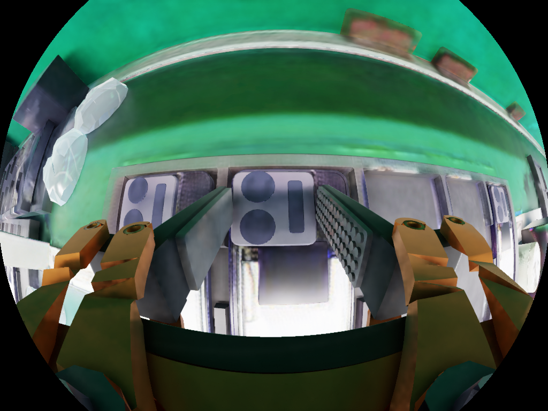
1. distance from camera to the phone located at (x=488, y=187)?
In camera coordinates, the phone located at (x=488, y=187) has a depth of 12.1 centimetres.
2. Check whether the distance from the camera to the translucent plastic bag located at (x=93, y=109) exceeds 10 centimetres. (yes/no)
Yes.
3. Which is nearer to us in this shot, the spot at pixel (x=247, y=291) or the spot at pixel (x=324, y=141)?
Of the two, the spot at pixel (x=247, y=291) and the spot at pixel (x=324, y=141), the one nearest the camera is the spot at pixel (x=247, y=291).
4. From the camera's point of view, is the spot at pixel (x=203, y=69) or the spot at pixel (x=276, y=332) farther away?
Of the two, the spot at pixel (x=276, y=332) and the spot at pixel (x=203, y=69), the farther is the spot at pixel (x=203, y=69).
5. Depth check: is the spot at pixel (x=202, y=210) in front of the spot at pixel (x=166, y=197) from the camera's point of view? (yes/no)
Yes.
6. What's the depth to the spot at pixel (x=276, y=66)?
The camera is separated from the spot at pixel (x=276, y=66) by 18.9 centimetres.
